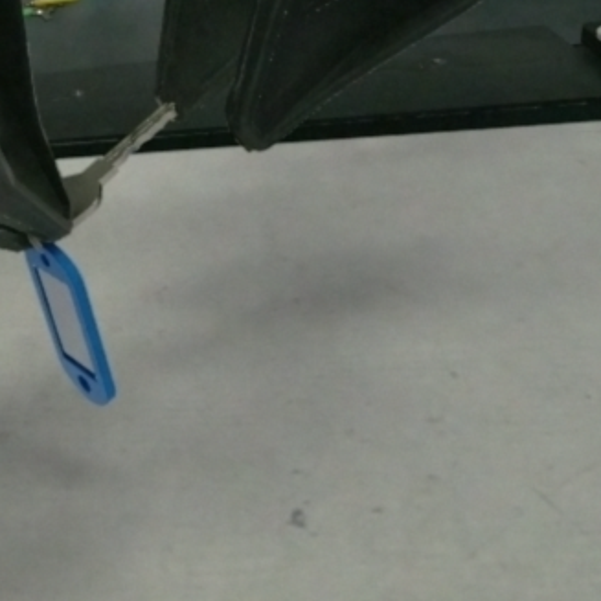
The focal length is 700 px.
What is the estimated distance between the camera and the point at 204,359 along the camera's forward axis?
244 mm

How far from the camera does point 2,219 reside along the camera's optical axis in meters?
0.138

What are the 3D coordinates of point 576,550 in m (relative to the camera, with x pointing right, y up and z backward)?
(0.063, -0.055, -0.190)

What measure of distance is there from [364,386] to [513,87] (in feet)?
0.827

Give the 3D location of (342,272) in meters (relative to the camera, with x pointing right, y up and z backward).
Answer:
(0.015, 0.013, -0.278)

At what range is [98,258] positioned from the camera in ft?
0.965

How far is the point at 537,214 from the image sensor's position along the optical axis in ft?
0.998

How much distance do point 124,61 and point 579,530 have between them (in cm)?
43.2

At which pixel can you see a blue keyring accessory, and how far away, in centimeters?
(68, 322), 17.3 centimeters

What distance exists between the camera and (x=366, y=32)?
18.6 centimetres

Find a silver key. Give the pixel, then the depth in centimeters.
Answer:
[98,173], 17.5 centimeters

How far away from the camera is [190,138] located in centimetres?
39.2

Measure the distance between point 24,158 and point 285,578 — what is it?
0.382ft

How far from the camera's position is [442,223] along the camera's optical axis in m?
0.302

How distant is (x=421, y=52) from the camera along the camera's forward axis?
465 millimetres
